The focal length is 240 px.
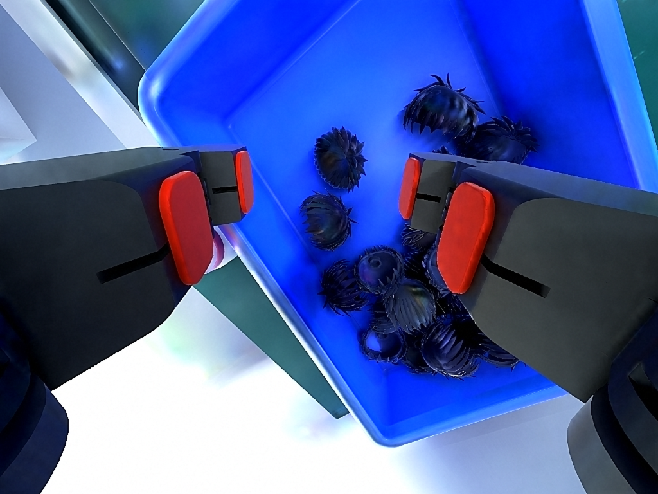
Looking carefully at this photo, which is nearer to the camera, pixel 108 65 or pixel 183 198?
pixel 183 198

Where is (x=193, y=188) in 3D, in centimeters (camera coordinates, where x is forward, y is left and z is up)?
(7.7, 4.4, 1.9)

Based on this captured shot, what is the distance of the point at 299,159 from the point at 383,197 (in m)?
0.10

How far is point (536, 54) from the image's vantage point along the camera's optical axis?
16.8cm

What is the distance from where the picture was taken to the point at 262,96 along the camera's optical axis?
24.7 cm

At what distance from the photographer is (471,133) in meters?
0.21

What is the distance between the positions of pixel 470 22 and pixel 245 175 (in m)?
0.24

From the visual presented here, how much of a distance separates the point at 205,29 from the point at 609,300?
0.770 feet

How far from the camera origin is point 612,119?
0.15m

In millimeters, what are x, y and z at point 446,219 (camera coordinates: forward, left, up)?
(89, -44, 11)

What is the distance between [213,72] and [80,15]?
307 millimetres

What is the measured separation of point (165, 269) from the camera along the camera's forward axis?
0.06 metres

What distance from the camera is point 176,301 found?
0.07 m

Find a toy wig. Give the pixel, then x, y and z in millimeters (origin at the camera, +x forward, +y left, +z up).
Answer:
(342,155), at (216, -13, 84)

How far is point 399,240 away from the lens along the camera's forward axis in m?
0.28

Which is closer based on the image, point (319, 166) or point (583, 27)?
point (583, 27)

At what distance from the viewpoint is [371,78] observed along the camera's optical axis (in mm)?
230

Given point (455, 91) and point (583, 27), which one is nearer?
point (583, 27)
